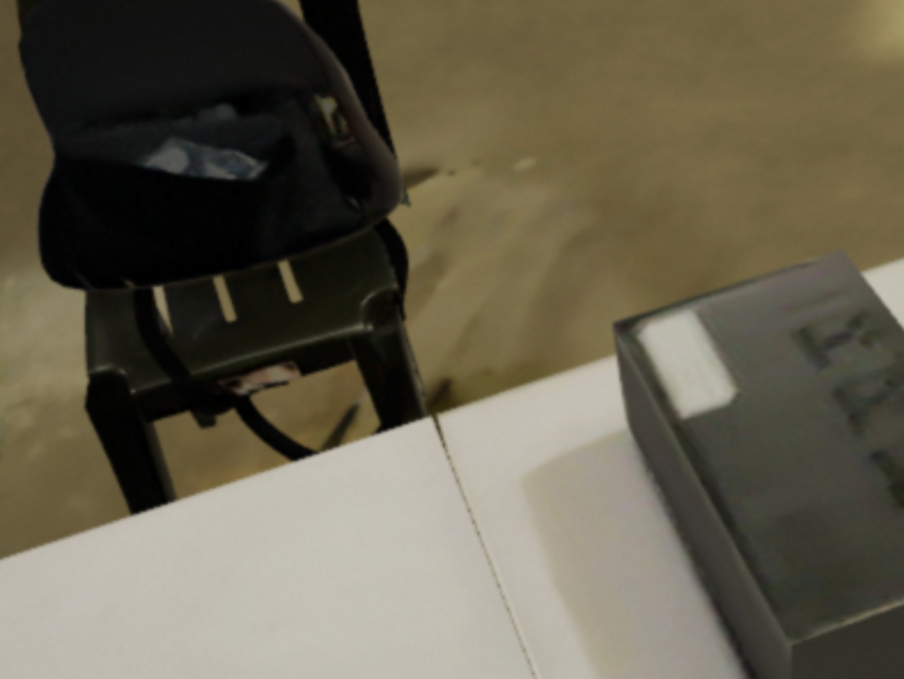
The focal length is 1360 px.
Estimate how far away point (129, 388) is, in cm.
151.6
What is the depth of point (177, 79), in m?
1.555
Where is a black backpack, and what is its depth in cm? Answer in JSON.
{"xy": [251, 106], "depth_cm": 156.1}
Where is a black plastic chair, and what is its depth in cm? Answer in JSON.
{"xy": [255, 342], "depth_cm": 153.2}
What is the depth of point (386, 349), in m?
1.534
